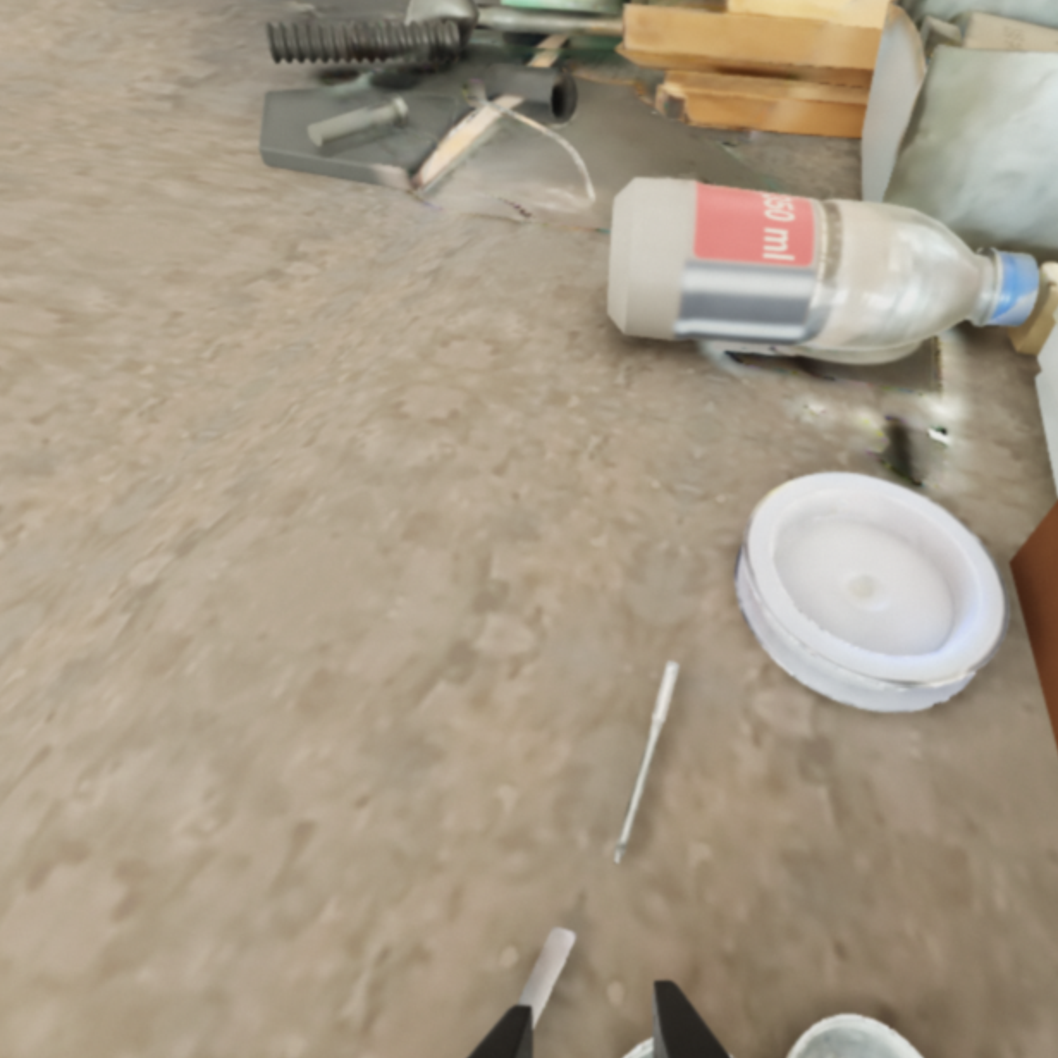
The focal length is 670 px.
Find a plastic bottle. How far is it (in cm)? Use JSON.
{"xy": [706, 246], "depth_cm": 25.7}
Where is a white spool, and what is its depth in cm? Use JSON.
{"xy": [855, 616], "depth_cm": 20.1}
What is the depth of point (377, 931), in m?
0.147
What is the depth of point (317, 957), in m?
0.143
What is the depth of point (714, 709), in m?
0.185
